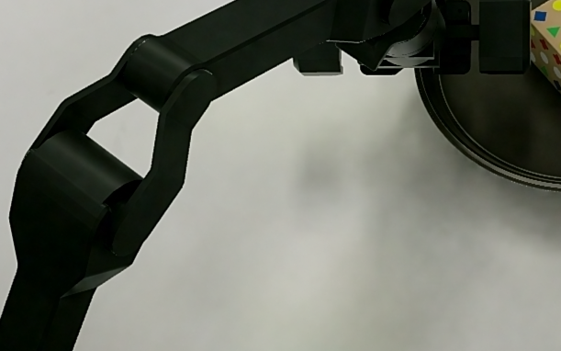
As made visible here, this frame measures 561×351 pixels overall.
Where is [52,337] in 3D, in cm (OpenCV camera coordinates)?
(-14.0, 10.0, 89.5)

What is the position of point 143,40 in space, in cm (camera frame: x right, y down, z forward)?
(-8.2, -8.0, 87.0)

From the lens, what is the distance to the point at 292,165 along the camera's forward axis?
1.238 metres

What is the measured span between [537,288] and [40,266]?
0.439m

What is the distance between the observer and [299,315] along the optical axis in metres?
1.167

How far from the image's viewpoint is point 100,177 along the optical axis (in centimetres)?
84.6

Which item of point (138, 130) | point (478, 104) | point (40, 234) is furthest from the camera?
point (138, 130)

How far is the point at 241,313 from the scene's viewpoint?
3.860 feet

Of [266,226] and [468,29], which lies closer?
[468,29]

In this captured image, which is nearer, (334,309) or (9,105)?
(334,309)

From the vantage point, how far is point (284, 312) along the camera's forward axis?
117.0 cm

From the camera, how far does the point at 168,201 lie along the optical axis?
868 mm

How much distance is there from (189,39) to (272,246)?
35.8 cm

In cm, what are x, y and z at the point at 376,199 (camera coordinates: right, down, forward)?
(8.0, 2.0, 120.7)

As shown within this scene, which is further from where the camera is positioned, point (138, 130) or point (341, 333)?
point (138, 130)

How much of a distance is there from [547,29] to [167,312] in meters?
0.383

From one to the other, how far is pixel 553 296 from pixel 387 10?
30.6 cm

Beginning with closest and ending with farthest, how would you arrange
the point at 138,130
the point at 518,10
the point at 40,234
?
the point at 40,234 < the point at 518,10 < the point at 138,130

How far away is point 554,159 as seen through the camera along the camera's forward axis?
116.4 cm

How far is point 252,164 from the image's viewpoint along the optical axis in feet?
4.084

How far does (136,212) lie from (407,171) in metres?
0.416

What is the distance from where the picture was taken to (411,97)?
1251 mm

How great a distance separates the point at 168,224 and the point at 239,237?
2.51 inches
